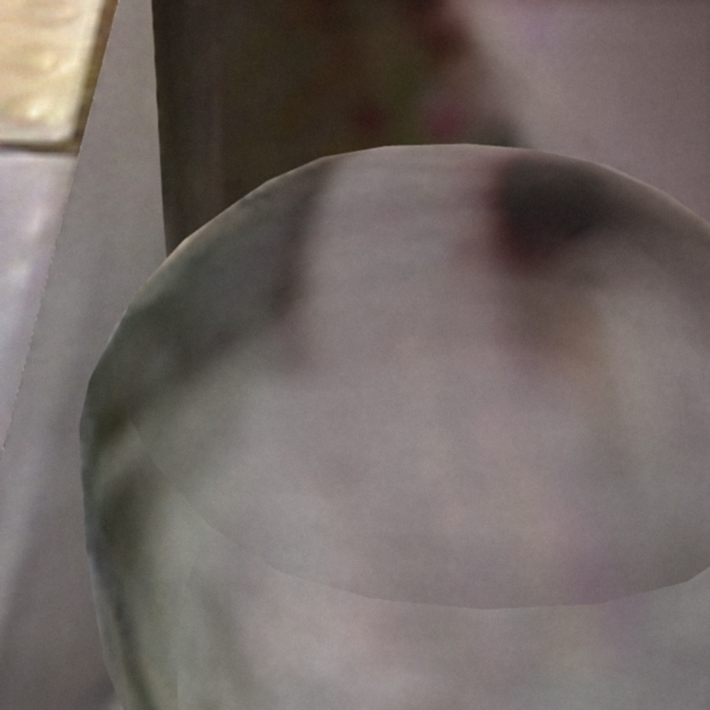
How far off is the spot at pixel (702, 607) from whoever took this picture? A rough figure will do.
roughly 30 centimetres

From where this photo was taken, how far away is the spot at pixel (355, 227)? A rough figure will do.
roughly 33 centimetres

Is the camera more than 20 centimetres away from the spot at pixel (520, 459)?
yes

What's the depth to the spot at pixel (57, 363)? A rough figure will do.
roughly 50 centimetres

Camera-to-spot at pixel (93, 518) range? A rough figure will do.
roughly 34 centimetres

